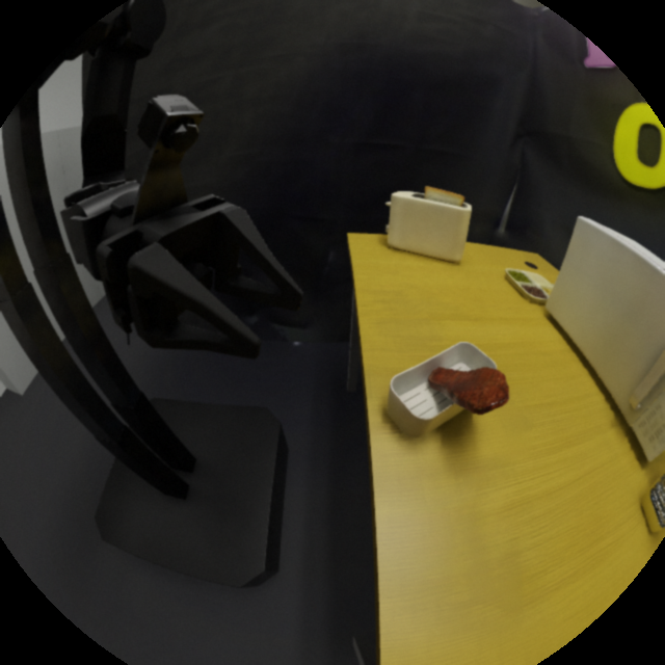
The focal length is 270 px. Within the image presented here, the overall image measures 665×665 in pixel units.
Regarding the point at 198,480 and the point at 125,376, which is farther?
the point at 198,480

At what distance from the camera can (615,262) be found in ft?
0.898

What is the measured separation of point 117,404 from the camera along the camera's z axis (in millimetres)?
459

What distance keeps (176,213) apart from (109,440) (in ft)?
1.708

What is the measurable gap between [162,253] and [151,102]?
83 mm

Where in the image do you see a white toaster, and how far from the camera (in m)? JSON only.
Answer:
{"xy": [445, 237], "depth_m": 0.649}

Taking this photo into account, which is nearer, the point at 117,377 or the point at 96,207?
the point at 96,207

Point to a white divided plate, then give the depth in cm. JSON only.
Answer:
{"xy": [538, 293], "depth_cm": 56.0}

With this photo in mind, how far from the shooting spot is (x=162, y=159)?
4.15 inches

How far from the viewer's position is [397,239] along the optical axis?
719mm

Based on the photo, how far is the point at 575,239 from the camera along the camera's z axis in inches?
14.68

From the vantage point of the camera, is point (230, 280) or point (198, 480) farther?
point (198, 480)

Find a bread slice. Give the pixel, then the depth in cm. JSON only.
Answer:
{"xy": [459, 201], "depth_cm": 59.7}

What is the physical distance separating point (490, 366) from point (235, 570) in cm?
74.7

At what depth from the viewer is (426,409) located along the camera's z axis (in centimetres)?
30.7

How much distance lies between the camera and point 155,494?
0.599m

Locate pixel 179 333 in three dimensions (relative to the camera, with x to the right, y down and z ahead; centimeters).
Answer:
(-9.0, 0.0, 14.1)

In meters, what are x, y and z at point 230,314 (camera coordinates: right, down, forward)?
(-0.050, -0.009, 0.125)

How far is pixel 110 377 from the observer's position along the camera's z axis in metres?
0.398

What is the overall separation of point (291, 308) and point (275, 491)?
74.2cm
